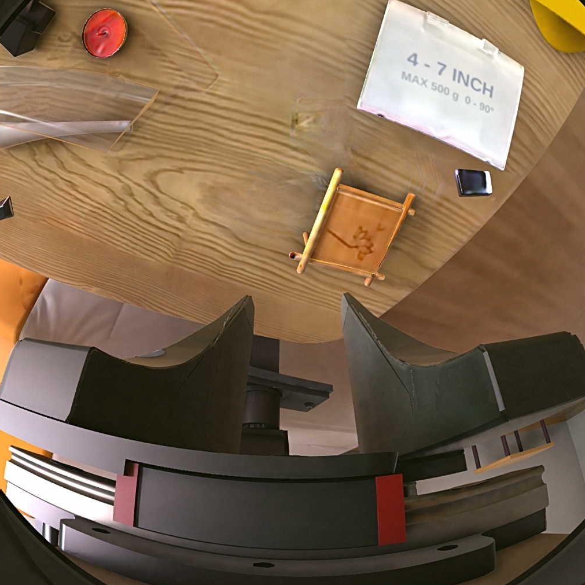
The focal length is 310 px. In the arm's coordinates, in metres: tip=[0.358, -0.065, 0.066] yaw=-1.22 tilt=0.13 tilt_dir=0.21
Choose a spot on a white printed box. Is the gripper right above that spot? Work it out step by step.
White printed box: at (422, 51)
Where the gripper would land: (294, 176)
Error right in the image ≈ 0.076 m
Error up in the image ≈ 0.099 m
Image right, in the arm's axes = (cos(yaw), sin(yaw)) = (cos(-1.22), sin(-1.22)) = (0.344, -0.939)
Image up, in the arm's axes = (-sin(yaw), cos(yaw)) = (0.939, 0.344)
Move = error right · image right + error up · image up = 0.076 · (0.344, -0.939) + 0.099 · (0.939, 0.344) = (0.119, -0.037) m
Goal = tip + move = (0.358, -0.065) + (0.119, -0.037) = (0.477, -0.102) m
Length of the move = √(0.119² + (-0.037)²) = 0.125 m
Lined up (within 0.02 m)? 0.125 ≥ 0.02, so no
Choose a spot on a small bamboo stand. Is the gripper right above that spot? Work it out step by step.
Small bamboo stand: at (367, 224)
Where the gripper would land: (294, 176)
Error right in the image ≈ 0.055 m
Error up in the image ≈ -0.035 m
Image right, in the arm's axes = (cos(yaw), sin(yaw)) = (cos(-1.22), sin(-1.22)) = (0.344, -0.939)
Image up, in the arm's axes = (-sin(yaw), cos(yaw)) = (0.939, 0.344)
Move = error right · image right + error up · image up = 0.055 · (0.344, -0.939) + (-0.035) · (0.939, 0.344) = (-0.014, -0.064) m
Goal = tip + move = (0.358, -0.065) + (-0.014, -0.064) = (0.344, -0.129) m
Length of the move = √((-0.014)² + (-0.064)²) = 0.066 m
Lined up (within 0.02 m)? 0.066 ≥ 0.02, so no
